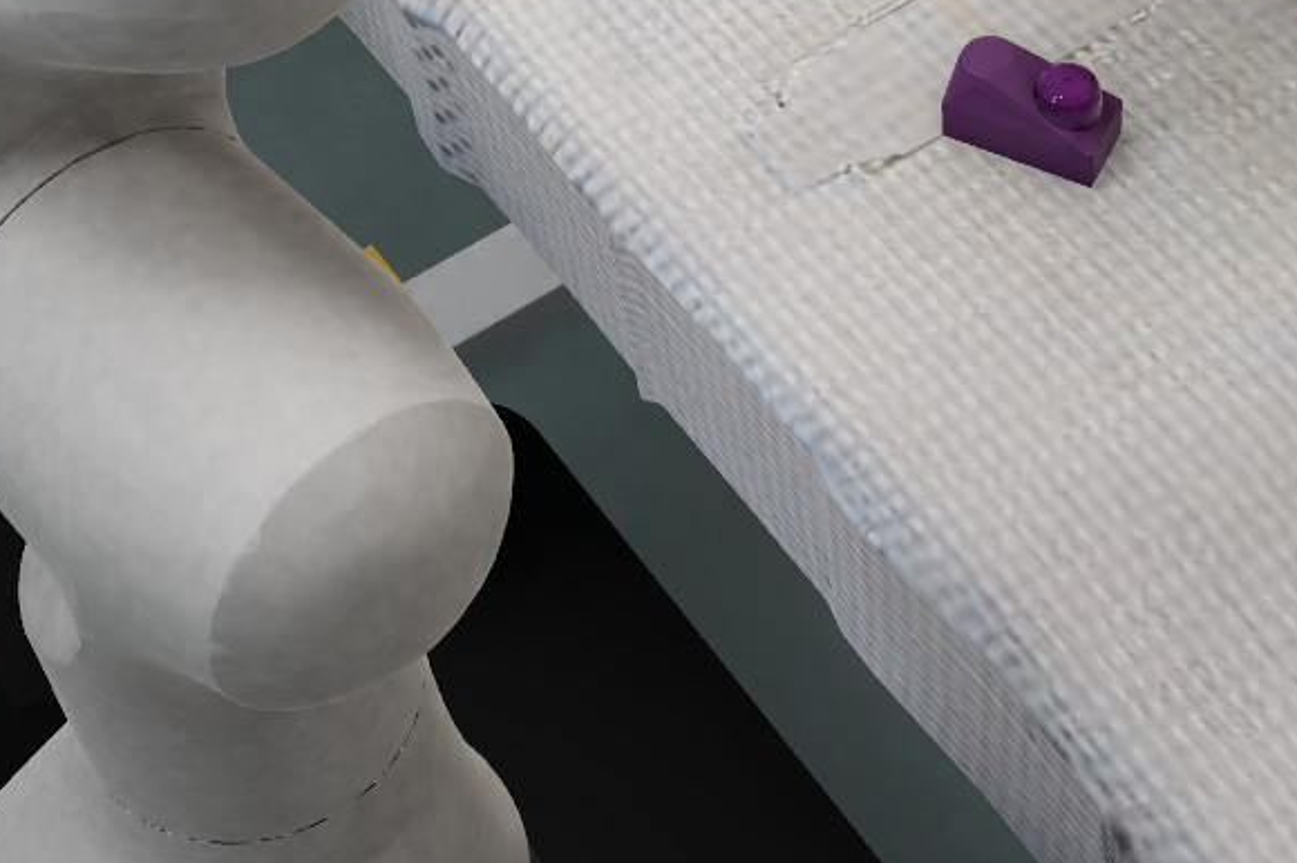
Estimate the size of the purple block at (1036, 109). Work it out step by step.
Physical size ≈ 7.0 cm
Endpoints: (950, 78), (1117, 138)
Apparent size = sqrt((1117 - 950)^2 + (138 - 78)^2) = 177 px
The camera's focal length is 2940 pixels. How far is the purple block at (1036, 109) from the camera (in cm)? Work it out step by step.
Depth = focal length * physical size / apparent size = 2940 * 7.0 / 177 = 116.3 cm
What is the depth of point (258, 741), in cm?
83.0
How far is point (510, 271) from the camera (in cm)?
206.7
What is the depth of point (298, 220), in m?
0.720
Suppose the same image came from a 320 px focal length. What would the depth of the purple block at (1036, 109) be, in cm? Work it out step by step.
Depth = focal length * physical size / apparent size = 320 * 7.0 / 177 = 12.7 cm
